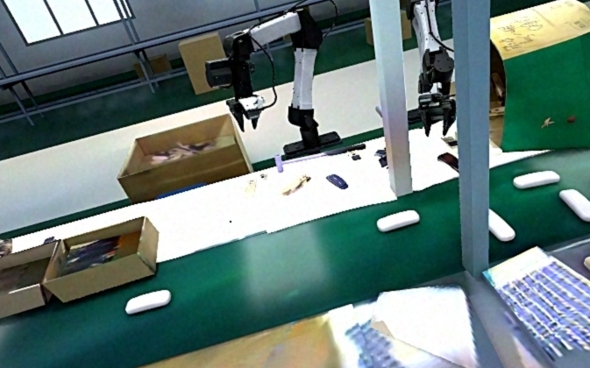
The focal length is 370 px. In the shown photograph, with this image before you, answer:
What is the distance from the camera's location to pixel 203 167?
231.2 centimetres

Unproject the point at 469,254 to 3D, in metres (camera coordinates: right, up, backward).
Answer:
(0.328, -0.132, -0.697)

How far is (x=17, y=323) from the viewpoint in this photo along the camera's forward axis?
908 mm

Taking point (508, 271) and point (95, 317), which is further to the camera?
point (95, 317)

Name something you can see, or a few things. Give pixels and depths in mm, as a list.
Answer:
- flat white sheet [448, 307]: 669 mm
- large box [564, 32]: 884 mm
- grey metal post [386, 20]: 737 mm

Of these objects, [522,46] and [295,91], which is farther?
[295,91]

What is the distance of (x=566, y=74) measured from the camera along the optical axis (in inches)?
34.23

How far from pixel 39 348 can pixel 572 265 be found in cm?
109.9

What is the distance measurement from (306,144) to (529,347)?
892mm

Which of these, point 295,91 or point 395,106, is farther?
point 295,91

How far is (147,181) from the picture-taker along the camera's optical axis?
7.609 ft

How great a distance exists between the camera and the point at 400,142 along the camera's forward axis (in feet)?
2.937

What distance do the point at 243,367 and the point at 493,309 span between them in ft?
1.472

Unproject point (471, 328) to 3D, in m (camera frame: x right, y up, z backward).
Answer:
(0.296, -0.241, -0.627)

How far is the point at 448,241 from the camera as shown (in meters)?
0.809

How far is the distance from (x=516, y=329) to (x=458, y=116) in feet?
1.185

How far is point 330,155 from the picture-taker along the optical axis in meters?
1.217

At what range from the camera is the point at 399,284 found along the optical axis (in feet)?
2.441
